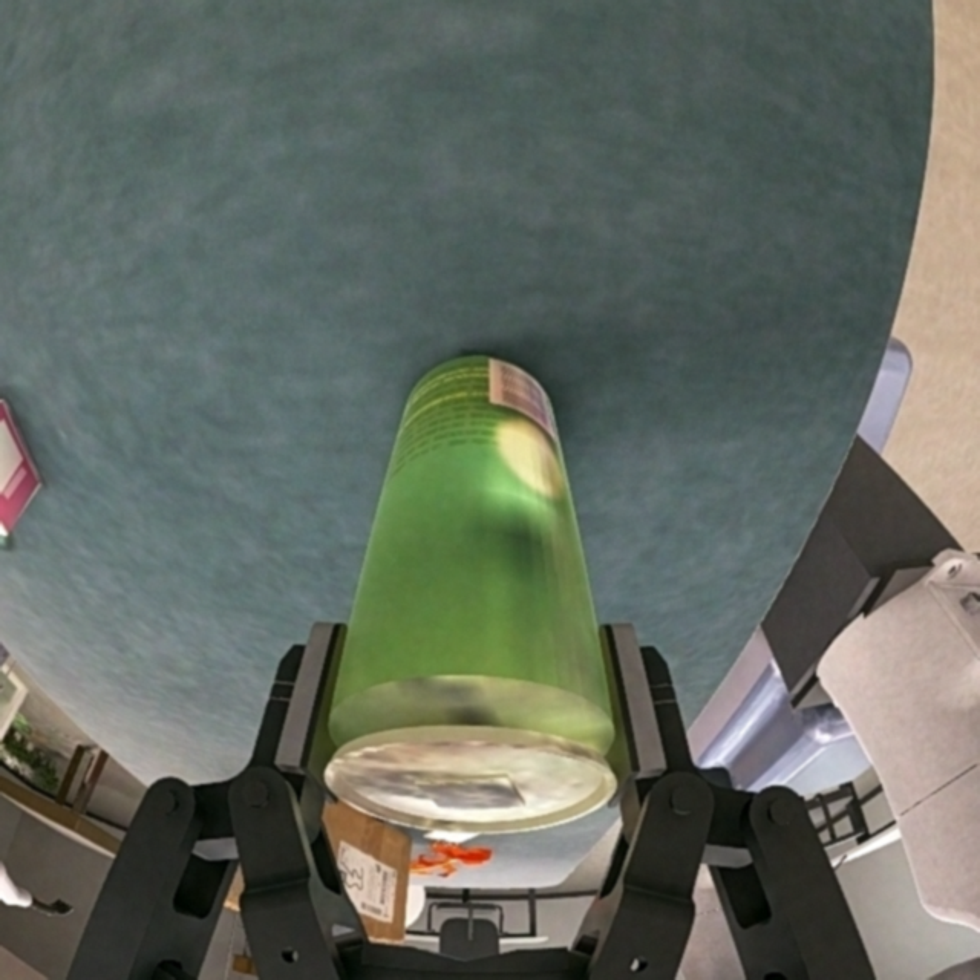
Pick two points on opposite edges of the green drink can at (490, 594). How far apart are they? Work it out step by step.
Actual span ≈ 5.1 cm
Edge pixels: (353, 601), (589, 589)
Apparent span = sqrt((589 - 353)^2 + (601 - 589)^2) = 236 px
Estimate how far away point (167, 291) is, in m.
0.160
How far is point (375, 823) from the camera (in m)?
0.504
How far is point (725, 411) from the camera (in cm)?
19.2
